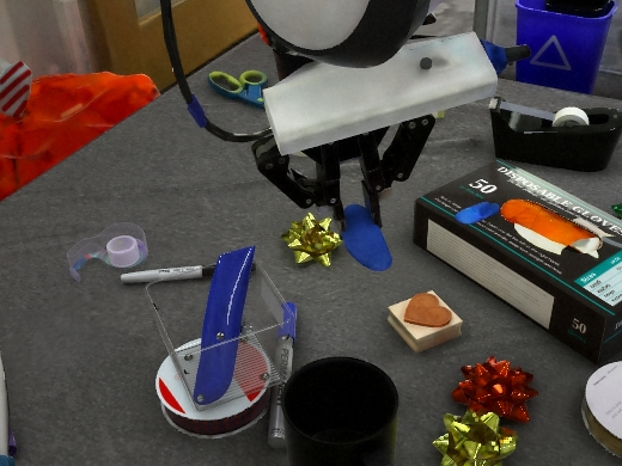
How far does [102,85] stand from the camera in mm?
2107

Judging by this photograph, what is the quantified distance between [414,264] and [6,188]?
1.198m

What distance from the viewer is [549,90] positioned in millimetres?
1163

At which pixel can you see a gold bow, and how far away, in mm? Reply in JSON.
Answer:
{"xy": [473, 457], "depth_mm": 627}

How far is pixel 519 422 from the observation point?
2.221ft

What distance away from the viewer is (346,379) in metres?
0.615

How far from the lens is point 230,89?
1208mm

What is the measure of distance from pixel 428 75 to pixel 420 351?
34.6 cm

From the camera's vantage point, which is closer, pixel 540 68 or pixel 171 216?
pixel 171 216

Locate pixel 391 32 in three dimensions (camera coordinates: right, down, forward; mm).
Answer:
(35, -87, 354)

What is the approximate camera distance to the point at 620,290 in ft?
2.370

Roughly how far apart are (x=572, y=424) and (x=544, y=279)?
13.3cm

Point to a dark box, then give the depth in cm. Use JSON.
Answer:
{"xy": [592, 299], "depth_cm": 71.5}

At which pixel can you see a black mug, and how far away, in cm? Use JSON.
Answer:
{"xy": [360, 453], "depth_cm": 54.6}

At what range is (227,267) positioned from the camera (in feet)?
2.289

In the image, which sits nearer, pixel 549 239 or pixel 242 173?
pixel 549 239

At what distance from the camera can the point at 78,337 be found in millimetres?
787

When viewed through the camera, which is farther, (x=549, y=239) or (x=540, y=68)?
(x=540, y=68)

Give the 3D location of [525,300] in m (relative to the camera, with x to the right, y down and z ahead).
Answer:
(0.203, 0.064, 0.771)

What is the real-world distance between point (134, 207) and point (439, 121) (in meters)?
0.423
